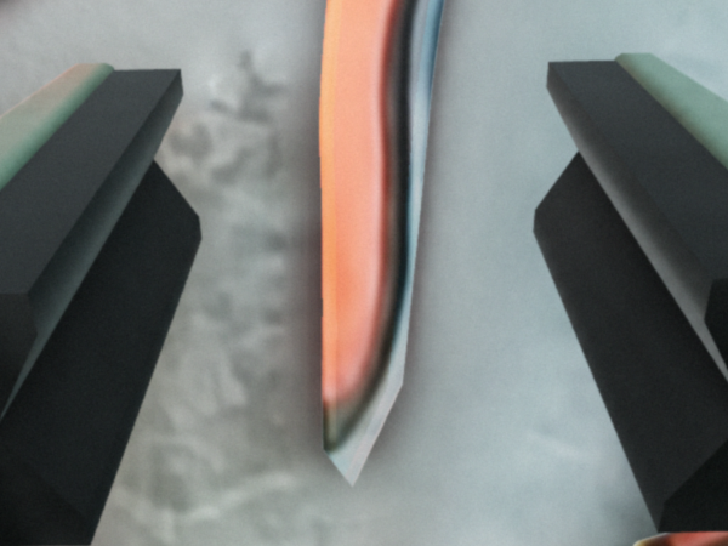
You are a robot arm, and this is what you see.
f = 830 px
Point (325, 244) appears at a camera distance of 15.0 centimeters.
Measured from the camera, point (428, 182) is 15.8 centimeters away.
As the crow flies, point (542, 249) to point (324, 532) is 10.4 centimeters.
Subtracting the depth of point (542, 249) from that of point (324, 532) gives 8.0 centimeters.
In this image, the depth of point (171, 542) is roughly 17.9 centimeters.
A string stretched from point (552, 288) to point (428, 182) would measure 3.2 centimeters.
